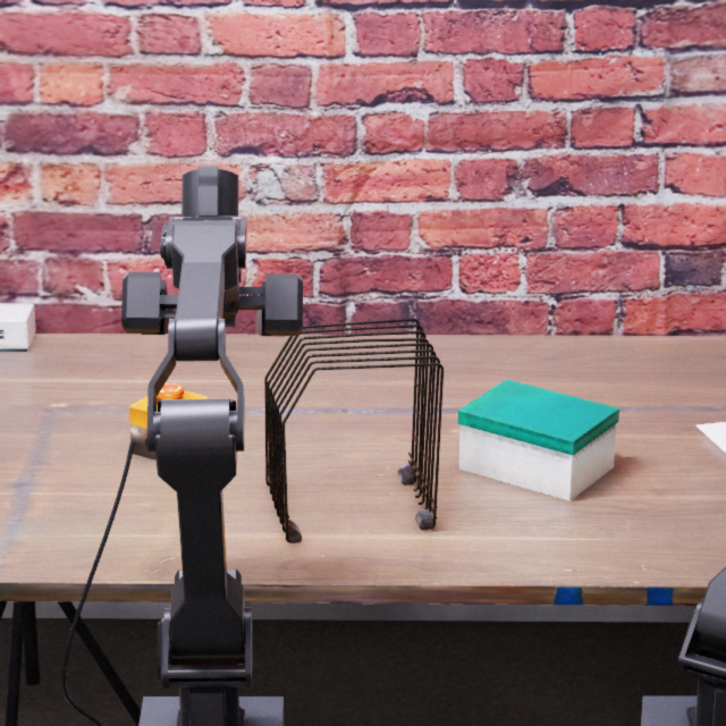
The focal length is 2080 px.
- What is the distance between the camera and the black wire file holder at pixel x=279, y=484 in feet? Digits only.
= 7.9
- What is the distance between the camera and pixel x=124, y=228 in feet? Digits only.
= 9.6
- What is the distance between the camera and pixel x=702, y=680 in feet? Digits only.
= 6.5
- What is the distance between the camera and pixel x=104, y=157 in feet? Digits only.
= 9.4
- What is the distance between the camera and pixel x=432, y=673 in feet? Digits only.
= 12.4
- What is the distance between the camera and pixel x=438, y=191 in feet? Digits only.
= 9.5
- What depth would a depth sensor at the camera report for pixel x=77, y=266 in feet? Digits only.
= 9.7
- Where along the depth axis is pixel x=624, y=594, counting from the camera in feet? Digits only.
= 7.5
